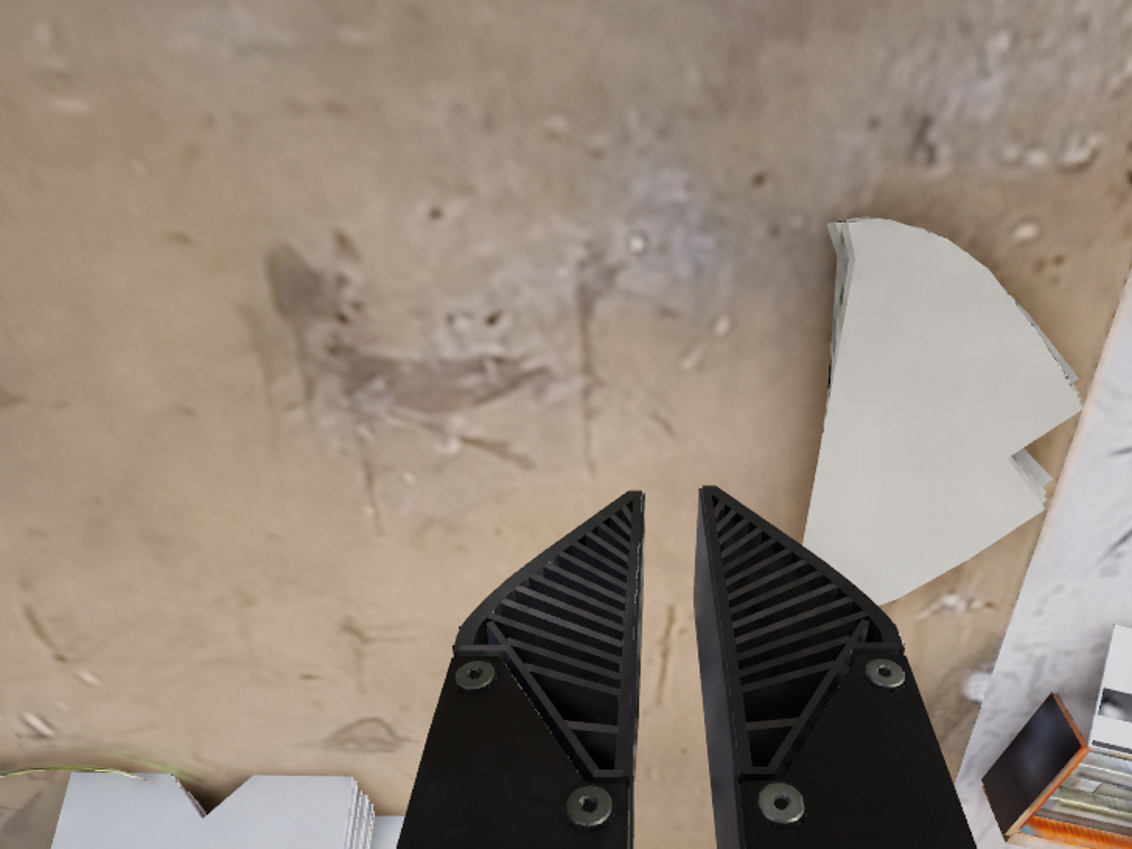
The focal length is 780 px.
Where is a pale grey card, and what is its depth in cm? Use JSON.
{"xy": [966, 372], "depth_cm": 17.1}
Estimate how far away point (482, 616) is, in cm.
11.0
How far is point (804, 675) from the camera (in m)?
0.099
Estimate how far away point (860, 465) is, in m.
0.184
